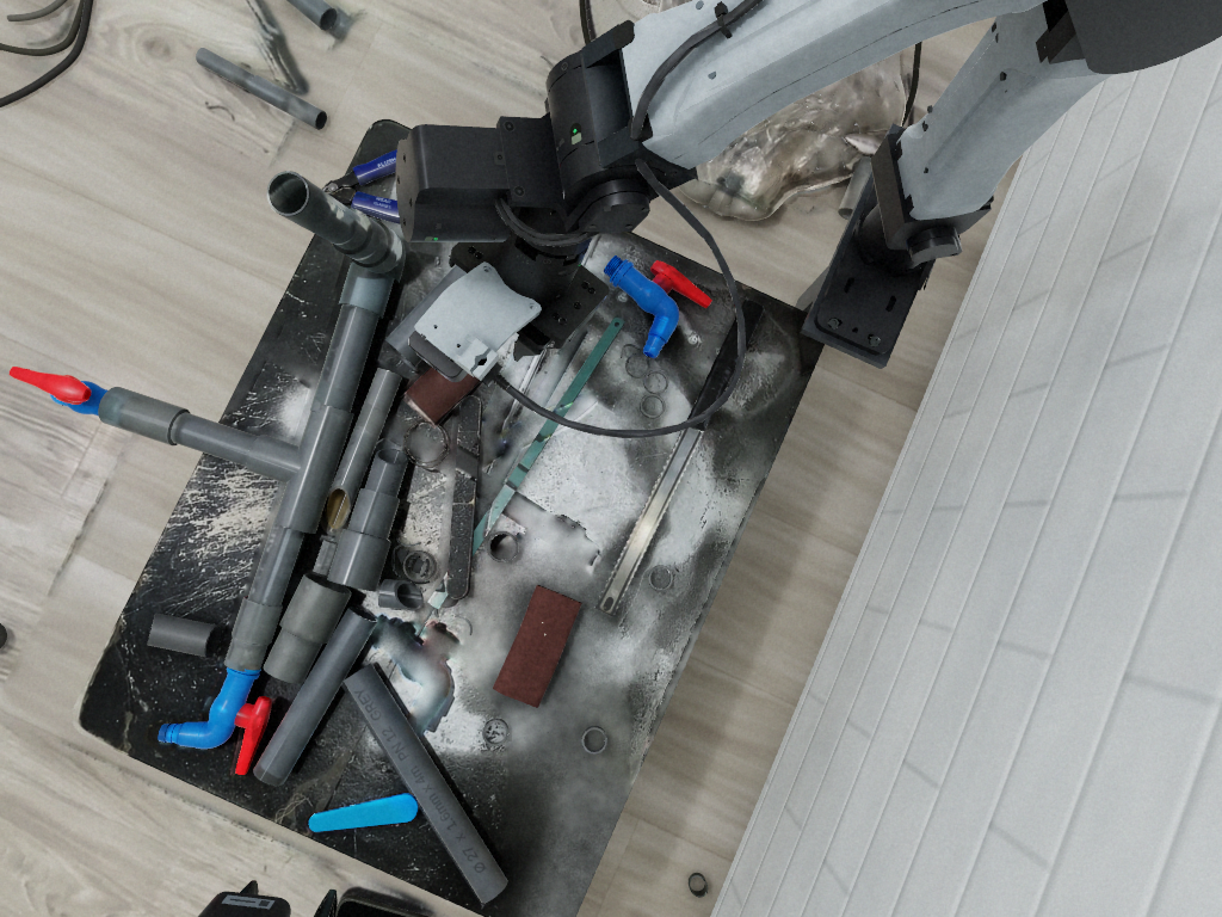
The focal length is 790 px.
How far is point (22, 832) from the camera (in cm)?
90.4
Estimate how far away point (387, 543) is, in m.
0.662
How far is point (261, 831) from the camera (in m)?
0.912
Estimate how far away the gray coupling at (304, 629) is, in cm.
63.8
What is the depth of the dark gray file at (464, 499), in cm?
68.6
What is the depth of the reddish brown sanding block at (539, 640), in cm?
65.3
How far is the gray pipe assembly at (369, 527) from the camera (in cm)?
68.6
